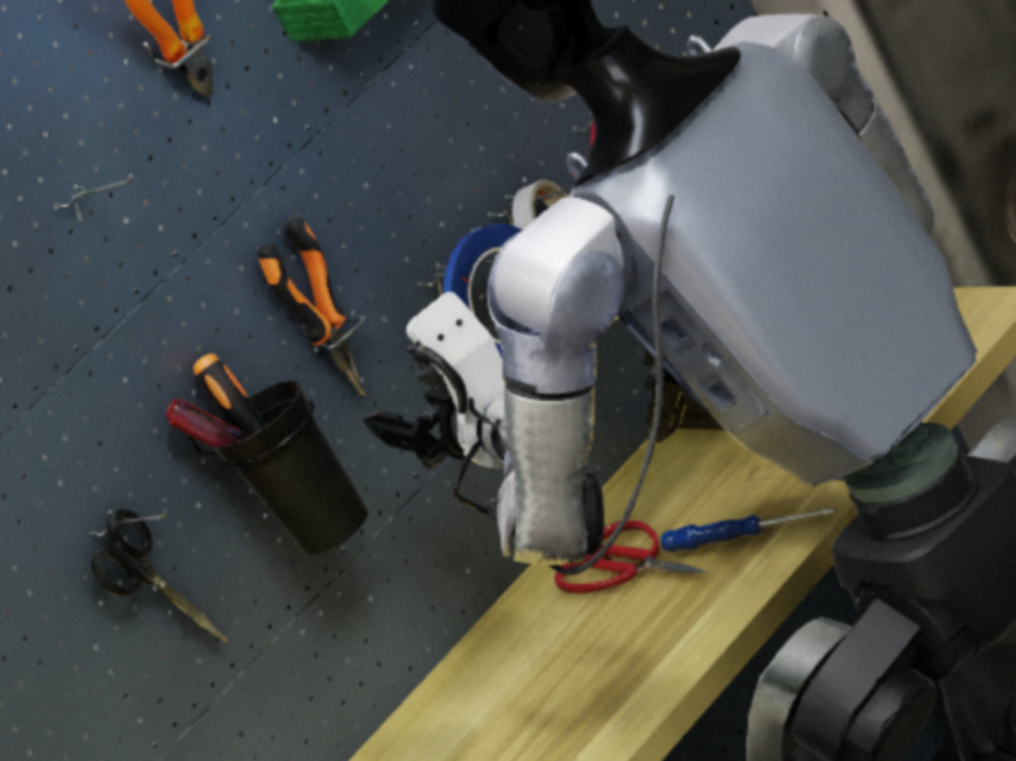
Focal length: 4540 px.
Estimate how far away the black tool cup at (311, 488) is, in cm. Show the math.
Real size ≈ 6.8 cm
Opposite edges: (273, 515), (344, 467)
Size in pixels = sqrt((344 - 273)^2 + (515 - 467)^2) = 86 px
Depth = focal length * real size / size in pixels = 4540 * 6.8 / 86 = 359.0 cm
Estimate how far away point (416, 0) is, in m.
3.772
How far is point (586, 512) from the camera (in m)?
3.287
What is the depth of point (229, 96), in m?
3.642
